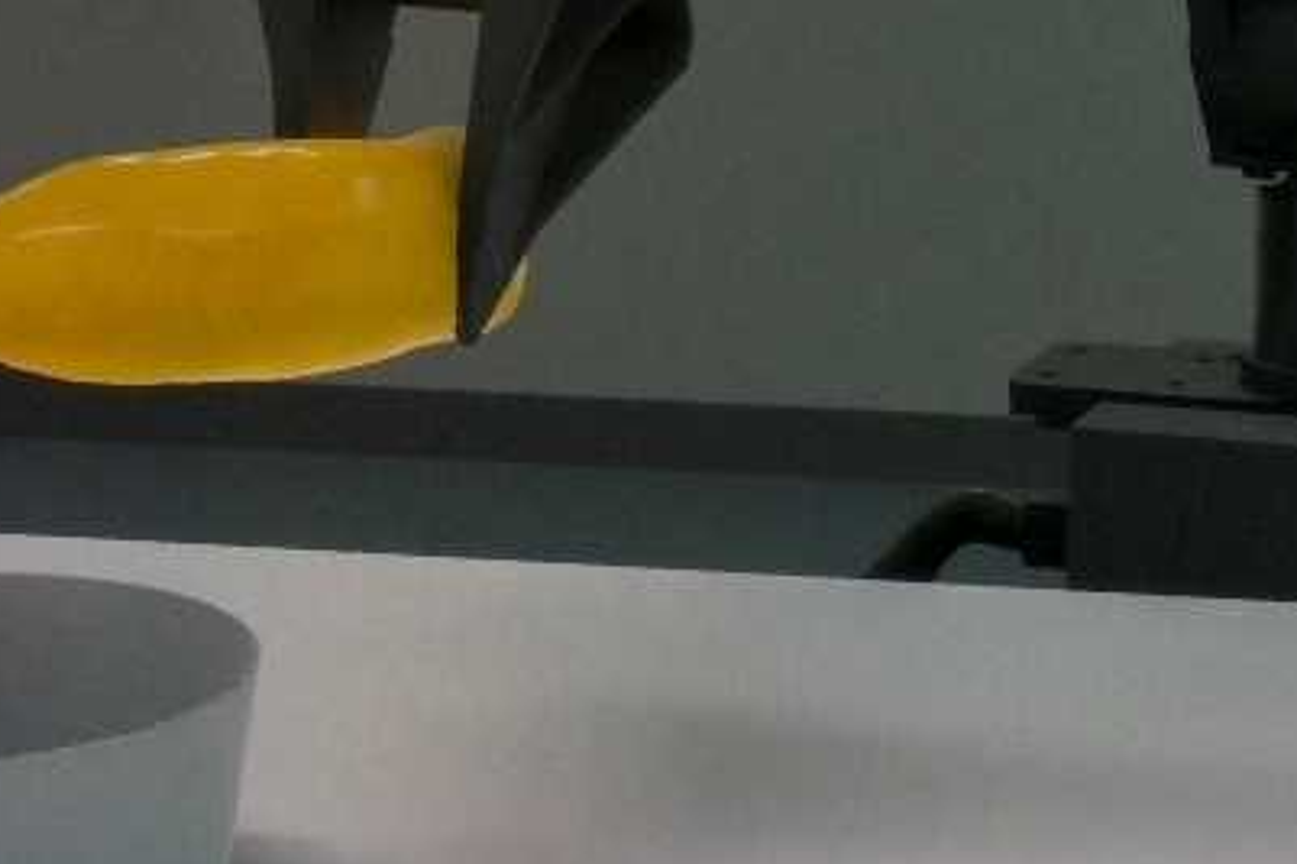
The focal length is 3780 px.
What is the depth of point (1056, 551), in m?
1.223
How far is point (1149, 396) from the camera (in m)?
1.110
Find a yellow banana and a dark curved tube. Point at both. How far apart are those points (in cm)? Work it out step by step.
Yellow banana: at (202, 302), depth ≈ 58.0 cm
Dark curved tube: at (984, 503), depth ≈ 119.6 cm
Offset in the image plane ≈ 13.3 cm
Depth offset = 119.6 − 58.0 = 61.6 cm
Total distance = √(offset in the image plane² + depth offset²) = √(13.3² + 61.6²) = 63.0 cm
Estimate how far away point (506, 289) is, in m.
0.651
